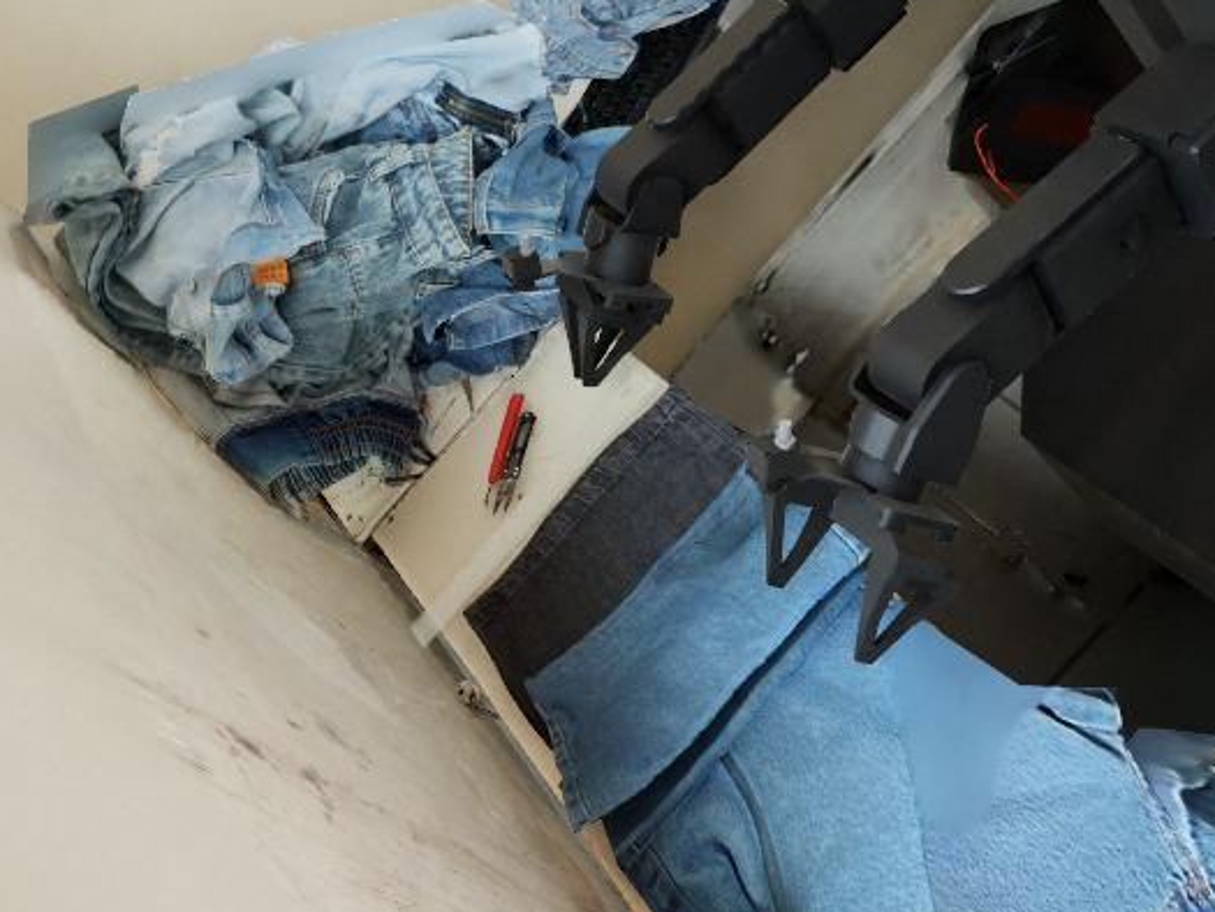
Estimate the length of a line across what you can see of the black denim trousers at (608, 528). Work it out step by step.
Actual span ≈ 28.3 cm
Opposite edges: (504, 686), (693, 400)
Apparent span = √((693 - 504)² + (686 - 400)²) = 343 px
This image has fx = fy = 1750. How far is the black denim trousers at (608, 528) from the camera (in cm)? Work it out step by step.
Distance = focal length · actual span / apparent span = 1750 · 28.3 / 343 = 144.4 cm
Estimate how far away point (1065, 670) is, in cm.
198.1
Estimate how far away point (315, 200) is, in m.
1.60
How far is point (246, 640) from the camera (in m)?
1.16
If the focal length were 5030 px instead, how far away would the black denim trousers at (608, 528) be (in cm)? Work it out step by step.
Distance = focal length · actual span / apparent span = 5030 · 28.3 / 343 = 415.0 cm
